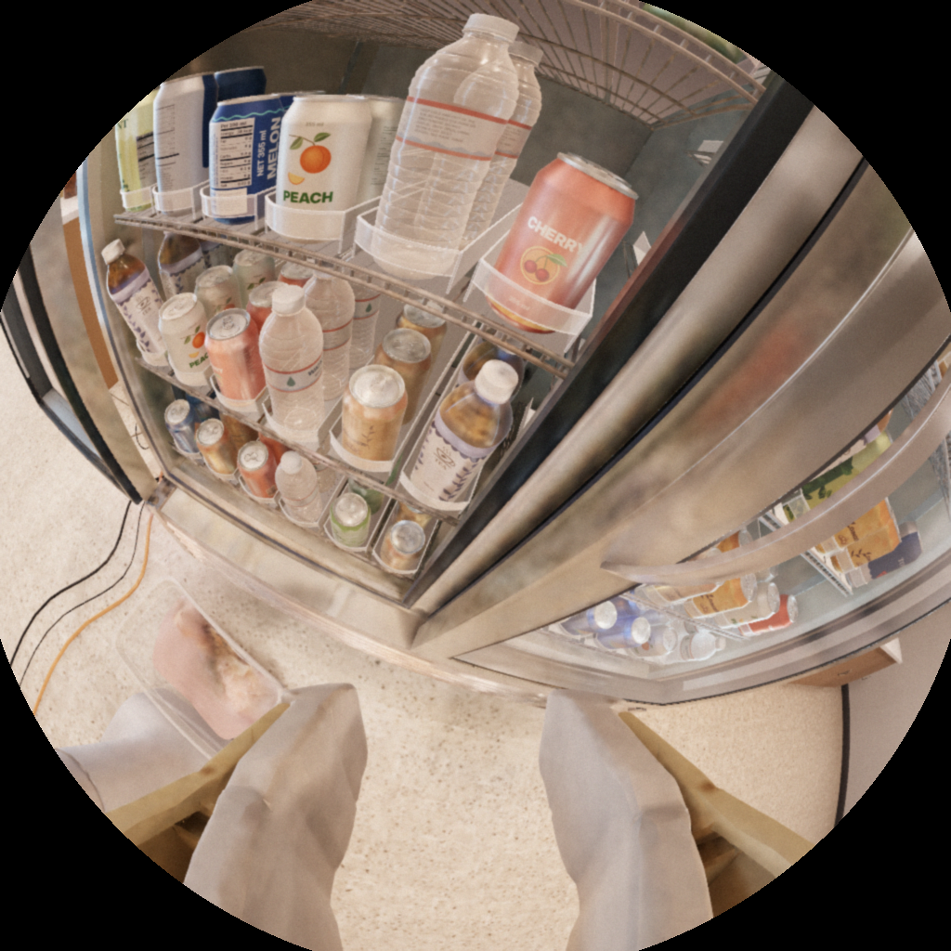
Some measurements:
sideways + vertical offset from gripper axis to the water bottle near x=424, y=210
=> 2.5 centimetres left; 22.5 centimetres up
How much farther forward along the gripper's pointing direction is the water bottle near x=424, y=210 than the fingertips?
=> 9.3 centimetres
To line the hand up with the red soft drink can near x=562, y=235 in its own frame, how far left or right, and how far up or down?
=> 5.5 centimetres right; 19.7 centimetres up
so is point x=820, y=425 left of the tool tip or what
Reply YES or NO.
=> NO
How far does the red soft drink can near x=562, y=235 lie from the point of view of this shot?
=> 15.8 centimetres
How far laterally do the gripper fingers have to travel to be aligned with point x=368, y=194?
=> 8.7 centimetres left
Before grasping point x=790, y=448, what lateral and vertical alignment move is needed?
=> 14.7 centimetres right; 7.4 centimetres up
